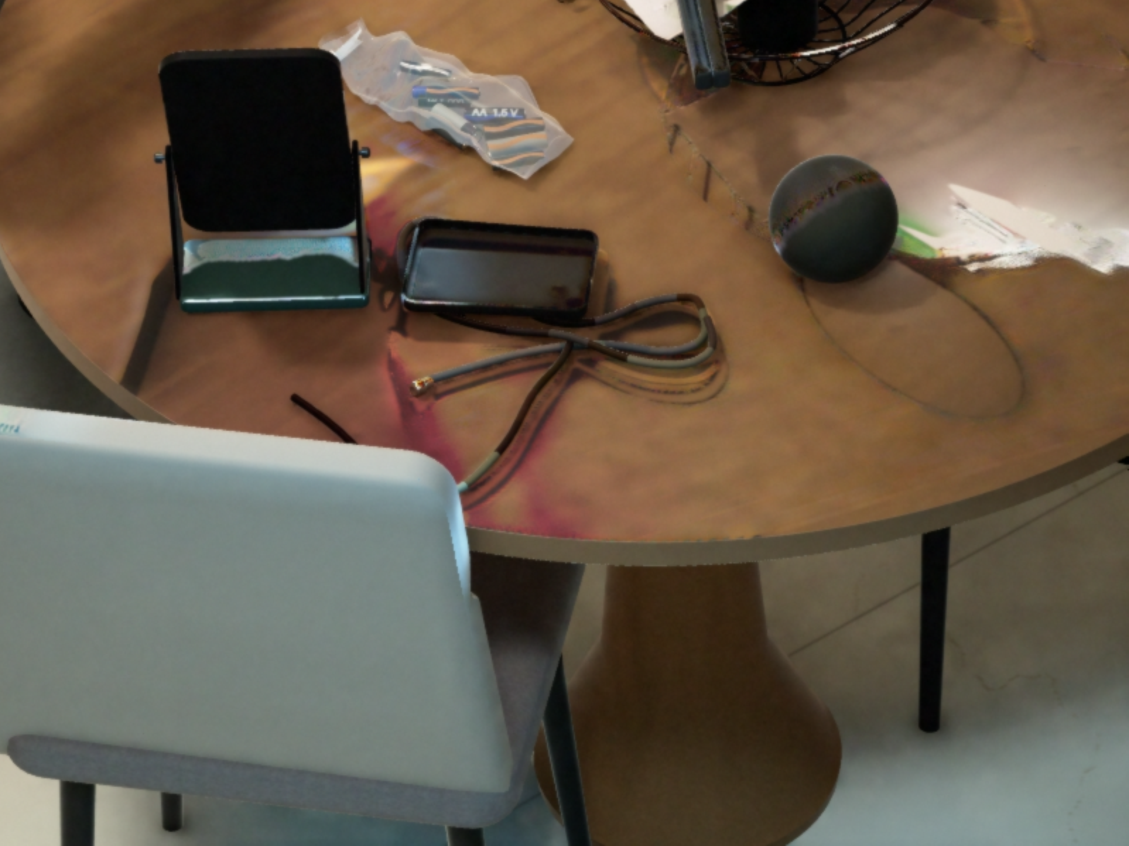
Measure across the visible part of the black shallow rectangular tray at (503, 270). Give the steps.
True size ~ 14.9 cm
Edges: (407, 263), (593, 277)
Apparent size = sqrt((593 - 407)**2 + (277 - 263)**2) = 187 px
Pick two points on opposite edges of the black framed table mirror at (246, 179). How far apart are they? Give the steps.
True size ~ 15.2 cm
Edges: (166, 182), (361, 177)
Apparent size = sqrt((361 - 166)**2 + (182 - 177)**2) = 195 px
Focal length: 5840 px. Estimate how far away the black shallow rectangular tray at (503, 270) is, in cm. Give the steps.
Depth = focal length * true size / apparent size = 5840 * 14.9 / 187 = 465.3 cm
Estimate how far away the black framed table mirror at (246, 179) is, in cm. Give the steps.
Depth = focal length * true size / apparent size = 5840 * 15.2 / 195 = 455.2 cm
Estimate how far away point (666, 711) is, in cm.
517.1
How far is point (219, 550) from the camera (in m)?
4.405
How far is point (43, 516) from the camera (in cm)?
441.5
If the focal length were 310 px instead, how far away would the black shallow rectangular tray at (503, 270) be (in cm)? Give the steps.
Depth = focal length * true size / apparent size = 310 * 14.9 / 187 = 24.7 cm
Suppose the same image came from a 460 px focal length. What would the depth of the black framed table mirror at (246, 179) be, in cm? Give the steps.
Depth = focal length * true size / apparent size = 460 * 15.2 / 195 = 35.9 cm
